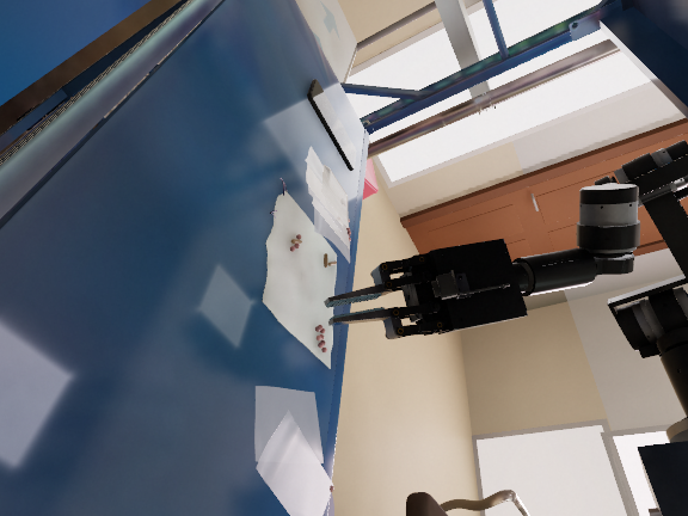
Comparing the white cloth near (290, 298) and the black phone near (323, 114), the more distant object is the black phone.
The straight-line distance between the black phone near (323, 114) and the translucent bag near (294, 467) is 55.1 cm.
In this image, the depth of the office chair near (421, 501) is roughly 148.0 cm.
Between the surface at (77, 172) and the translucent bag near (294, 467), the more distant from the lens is the translucent bag near (294, 467).
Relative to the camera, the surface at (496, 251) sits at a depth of 57.3 cm.
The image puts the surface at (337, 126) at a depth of 82.7 cm.
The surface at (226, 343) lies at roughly 39.8 cm from the camera.
